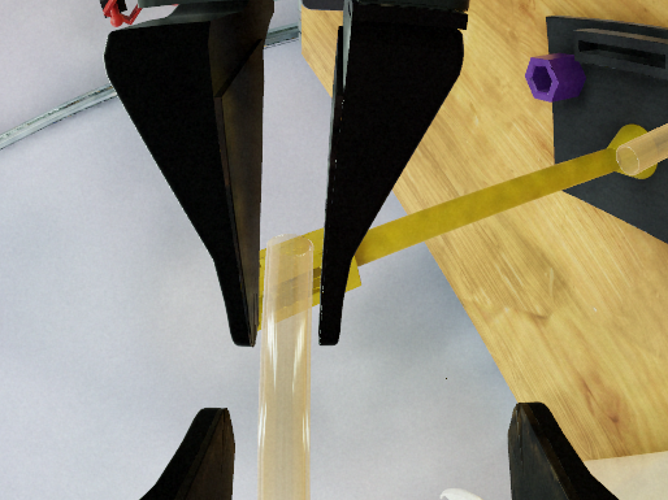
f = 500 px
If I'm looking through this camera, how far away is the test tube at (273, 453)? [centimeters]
Estimated at 10.3 cm.
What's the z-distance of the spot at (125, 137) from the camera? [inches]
Estimated at 28.2 in.
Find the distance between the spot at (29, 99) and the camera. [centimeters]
That's 69.4 cm.
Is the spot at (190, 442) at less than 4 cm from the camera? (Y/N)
N
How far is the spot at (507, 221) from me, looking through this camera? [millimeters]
422 mm, roughly.
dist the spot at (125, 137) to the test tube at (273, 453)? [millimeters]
Estimated: 721 mm.
